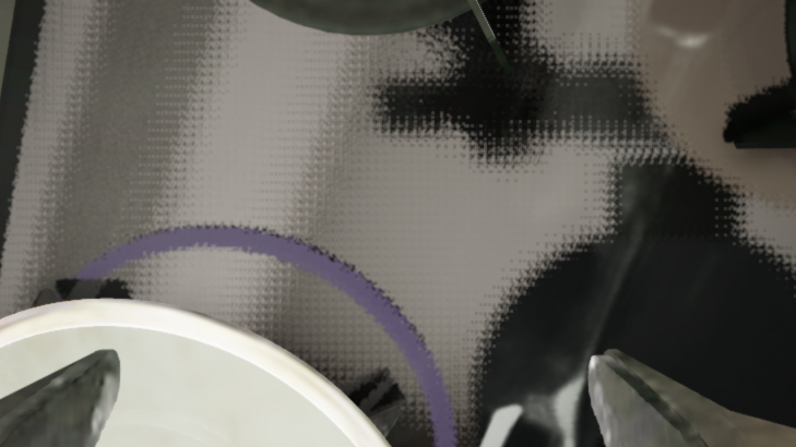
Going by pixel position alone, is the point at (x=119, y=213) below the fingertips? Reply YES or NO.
NO
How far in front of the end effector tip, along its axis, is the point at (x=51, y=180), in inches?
~7.2 in
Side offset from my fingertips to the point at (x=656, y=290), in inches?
right 3.9 in
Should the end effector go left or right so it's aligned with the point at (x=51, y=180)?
left
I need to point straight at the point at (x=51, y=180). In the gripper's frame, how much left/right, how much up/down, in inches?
left 4.6 in and down 0.7 in
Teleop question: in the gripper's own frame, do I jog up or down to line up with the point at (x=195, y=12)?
up
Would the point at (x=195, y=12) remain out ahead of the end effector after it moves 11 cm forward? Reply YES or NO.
YES
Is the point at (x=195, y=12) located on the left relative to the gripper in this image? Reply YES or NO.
YES
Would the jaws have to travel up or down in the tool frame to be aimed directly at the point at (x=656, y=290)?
down
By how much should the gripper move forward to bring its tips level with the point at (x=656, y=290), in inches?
~6.1 in
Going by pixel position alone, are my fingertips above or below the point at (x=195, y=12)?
below
